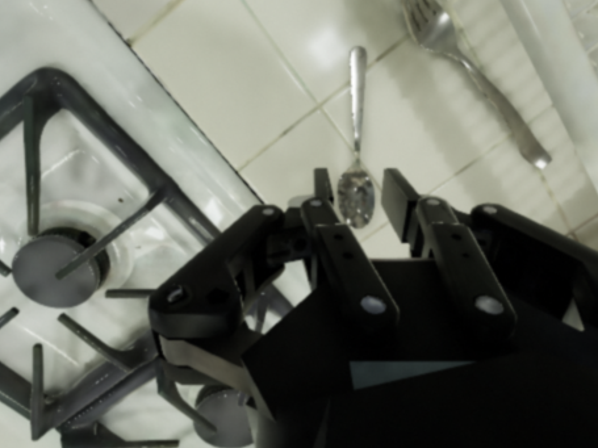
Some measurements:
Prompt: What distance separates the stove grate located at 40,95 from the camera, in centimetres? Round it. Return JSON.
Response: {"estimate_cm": 20}

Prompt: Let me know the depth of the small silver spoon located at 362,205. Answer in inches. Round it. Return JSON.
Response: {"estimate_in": 10}

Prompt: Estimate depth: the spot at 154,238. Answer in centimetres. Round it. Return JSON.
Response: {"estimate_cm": 30}

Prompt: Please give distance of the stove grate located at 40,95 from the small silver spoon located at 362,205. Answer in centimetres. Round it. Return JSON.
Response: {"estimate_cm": 23}

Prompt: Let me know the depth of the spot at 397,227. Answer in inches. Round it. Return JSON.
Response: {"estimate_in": 6}

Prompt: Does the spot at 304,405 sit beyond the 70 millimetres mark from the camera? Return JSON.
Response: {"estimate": false}

